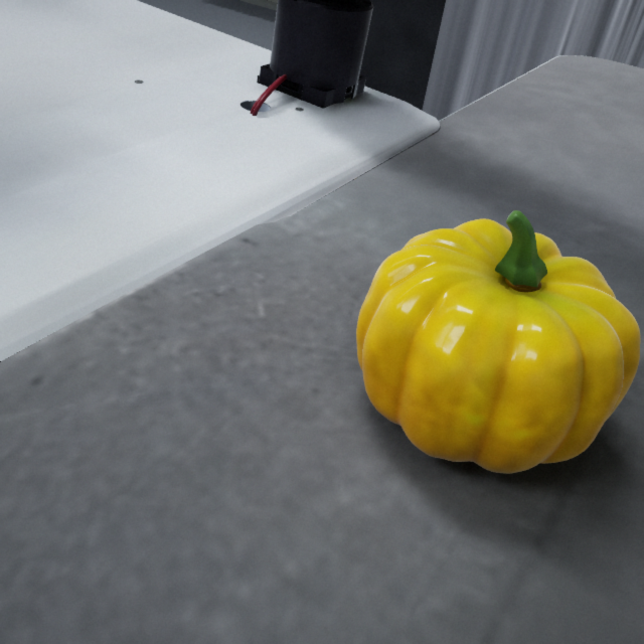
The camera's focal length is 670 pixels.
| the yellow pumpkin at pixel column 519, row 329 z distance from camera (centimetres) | 17.3 |
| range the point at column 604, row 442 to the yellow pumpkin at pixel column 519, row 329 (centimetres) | 7.3 |
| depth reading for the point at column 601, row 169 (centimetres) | 42.2 |
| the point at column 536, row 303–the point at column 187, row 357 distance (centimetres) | 11.6 |
